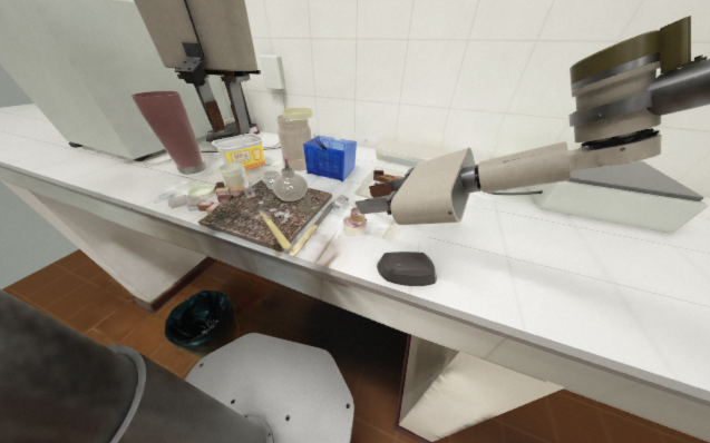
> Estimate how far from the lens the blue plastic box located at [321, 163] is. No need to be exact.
roughly 0.60 m
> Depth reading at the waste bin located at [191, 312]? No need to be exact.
roughly 1.07 m
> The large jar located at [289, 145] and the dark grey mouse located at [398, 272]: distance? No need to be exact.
roughly 0.47 m
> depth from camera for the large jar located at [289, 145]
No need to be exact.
roughly 0.60 m
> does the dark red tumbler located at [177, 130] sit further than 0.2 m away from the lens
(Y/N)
Y
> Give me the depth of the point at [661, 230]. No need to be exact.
roughly 0.45 m
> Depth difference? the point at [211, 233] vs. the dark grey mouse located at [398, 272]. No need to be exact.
roughly 0.10 m
